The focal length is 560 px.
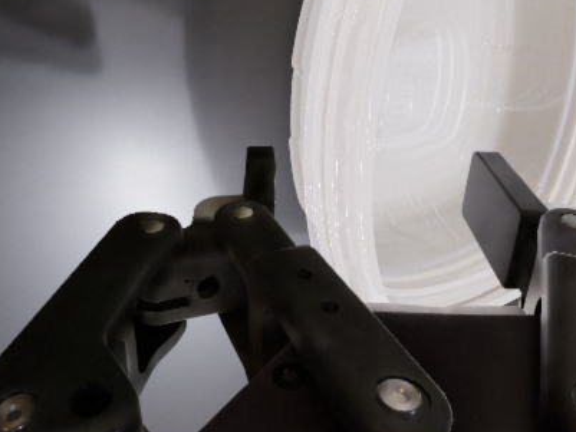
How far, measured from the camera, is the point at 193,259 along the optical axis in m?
0.114

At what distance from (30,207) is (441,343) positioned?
6.32 inches

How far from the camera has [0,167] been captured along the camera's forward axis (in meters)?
0.188

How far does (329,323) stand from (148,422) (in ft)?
0.707

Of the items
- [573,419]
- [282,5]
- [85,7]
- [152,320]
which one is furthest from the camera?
[282,5]

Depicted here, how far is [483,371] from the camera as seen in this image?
8.8cm

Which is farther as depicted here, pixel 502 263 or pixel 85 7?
pixel 85 7

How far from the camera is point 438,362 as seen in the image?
0.291 feet

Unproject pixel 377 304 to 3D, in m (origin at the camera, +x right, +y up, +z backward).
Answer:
(0.015, -0.015, -0.100)

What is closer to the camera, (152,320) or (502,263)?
(152,320)

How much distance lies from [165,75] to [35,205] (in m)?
0.068

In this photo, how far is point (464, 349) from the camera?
0.091 m

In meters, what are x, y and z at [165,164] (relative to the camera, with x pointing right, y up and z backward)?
(-0.049, 0.021, -0.224)

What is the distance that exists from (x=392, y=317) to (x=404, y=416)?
1.04 inches

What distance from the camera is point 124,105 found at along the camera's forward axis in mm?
205

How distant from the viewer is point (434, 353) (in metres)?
0.090

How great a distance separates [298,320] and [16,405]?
3.9cm

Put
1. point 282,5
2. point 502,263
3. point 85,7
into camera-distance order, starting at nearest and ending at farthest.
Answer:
1. point 502,263
2. point 85,7
3. point 282,5

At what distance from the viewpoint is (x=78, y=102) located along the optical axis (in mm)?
195

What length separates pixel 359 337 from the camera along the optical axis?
3.21 inches

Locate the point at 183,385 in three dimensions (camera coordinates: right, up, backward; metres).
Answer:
(-0.050, -0.080, -0.274)

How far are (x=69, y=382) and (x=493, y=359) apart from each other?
62mm

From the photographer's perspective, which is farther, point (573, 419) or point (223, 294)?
point (223, 294)
